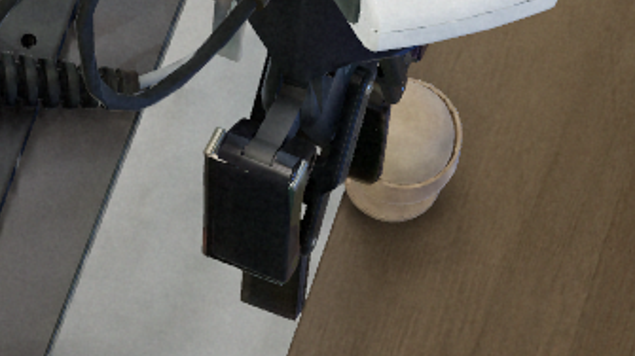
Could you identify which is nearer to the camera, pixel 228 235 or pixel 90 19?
pixel 90 19

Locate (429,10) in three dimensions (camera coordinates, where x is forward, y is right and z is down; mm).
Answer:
(1076, 33, -50)

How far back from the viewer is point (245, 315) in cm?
219.4

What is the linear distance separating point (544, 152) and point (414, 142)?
0.100 m

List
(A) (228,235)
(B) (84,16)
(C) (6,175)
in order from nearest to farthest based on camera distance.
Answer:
(B) (84,16)
(A) (228,235)
(C) (6,175)

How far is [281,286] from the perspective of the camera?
4.057ft

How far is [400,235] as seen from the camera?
58.53 inches

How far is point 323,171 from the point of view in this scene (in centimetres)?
120.0

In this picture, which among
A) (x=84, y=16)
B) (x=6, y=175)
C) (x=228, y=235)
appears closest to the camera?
(x=84, y=16)

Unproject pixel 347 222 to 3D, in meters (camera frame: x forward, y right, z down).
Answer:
(1.487, 0.012, 0.018)

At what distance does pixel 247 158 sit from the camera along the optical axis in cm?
115.7

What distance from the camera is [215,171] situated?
1.165 meters

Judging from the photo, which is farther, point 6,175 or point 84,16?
point 6,175

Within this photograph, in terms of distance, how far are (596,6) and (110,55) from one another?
0.679ft

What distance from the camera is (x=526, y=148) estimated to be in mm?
1501

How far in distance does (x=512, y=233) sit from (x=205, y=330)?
71.8cm

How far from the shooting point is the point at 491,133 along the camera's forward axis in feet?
4.928

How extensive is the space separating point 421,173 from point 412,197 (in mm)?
19

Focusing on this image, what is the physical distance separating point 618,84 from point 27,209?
254 mm

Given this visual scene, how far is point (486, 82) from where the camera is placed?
4.949 feet

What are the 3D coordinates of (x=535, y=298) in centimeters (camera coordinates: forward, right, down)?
(148.2, 8.9, 4.9)

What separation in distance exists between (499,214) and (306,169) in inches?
13.49
